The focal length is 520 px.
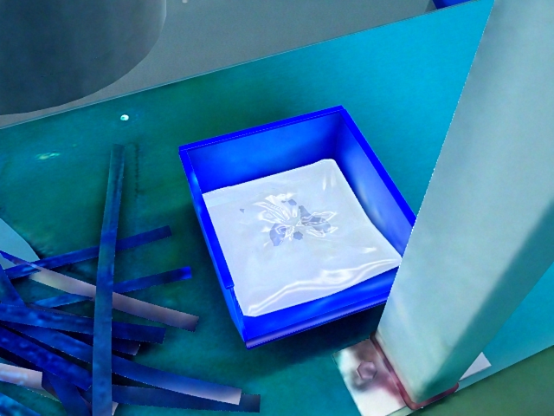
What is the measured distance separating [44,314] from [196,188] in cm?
9.8

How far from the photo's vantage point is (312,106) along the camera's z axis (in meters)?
0.37

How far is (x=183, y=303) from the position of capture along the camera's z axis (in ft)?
0.91

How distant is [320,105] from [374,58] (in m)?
0.07

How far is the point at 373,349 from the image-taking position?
10.24 inches

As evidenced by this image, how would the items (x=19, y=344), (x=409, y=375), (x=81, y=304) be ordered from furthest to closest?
(x=81, y=304), (x=19, y=344), (x=409, y=375)

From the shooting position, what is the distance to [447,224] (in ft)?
0.54

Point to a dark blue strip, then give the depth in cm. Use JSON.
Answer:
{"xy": [13, 310], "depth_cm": 26.2}

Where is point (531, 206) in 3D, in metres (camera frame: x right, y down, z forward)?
(0.061, 0.000, 0.127)

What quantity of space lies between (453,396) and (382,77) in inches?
9.20

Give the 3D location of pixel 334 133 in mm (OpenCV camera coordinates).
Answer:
(34, -45, 312)

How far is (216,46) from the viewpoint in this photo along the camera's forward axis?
1662 mm

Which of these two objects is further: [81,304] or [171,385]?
[81,304]

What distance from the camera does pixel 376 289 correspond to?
0.26 meters

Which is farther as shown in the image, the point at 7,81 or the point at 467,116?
the point at 467,116

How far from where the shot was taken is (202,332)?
0.27 metres

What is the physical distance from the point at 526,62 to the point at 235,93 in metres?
0.28

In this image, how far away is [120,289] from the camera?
0.926 feet
